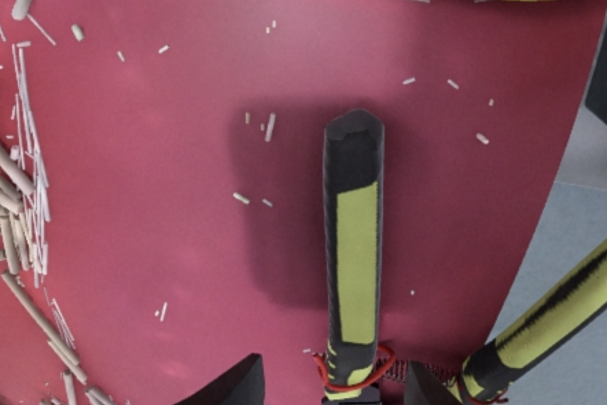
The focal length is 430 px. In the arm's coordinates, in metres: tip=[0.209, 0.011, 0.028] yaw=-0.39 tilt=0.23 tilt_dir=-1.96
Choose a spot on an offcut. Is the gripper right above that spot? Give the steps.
Offcut: pixel (63, 349)
Where the gripper would land: (338, 320)
Error right in the picture ≈ -0.135 m
Error up in the picture ≈ -0.052 m
Picture right, in the arm's axes = (cos(yaw), sin(yaw)) = (cos(-0.39), sin(-0.39)) = (0.925, -0.380)
Picture up, in the arm's axes = (-sin(yaw), cos(yaw)) = (0.380, 0.925)
Move = error right × picture right + error up × picture up = -0.135 × (0.925, -0.380) + (-0.052) × (0.380, 0.925) = (-0.145, 0.003) m
Target = tip + move = (0.209, 0.011) + (-0.145, 0.003) = (0.064, 0.014) m
Length of the move = √((-0.145)² + 0.003²) = 0.145 m
Lined up (within 0.02 m)? 0.145 ≥ 0.02, so no
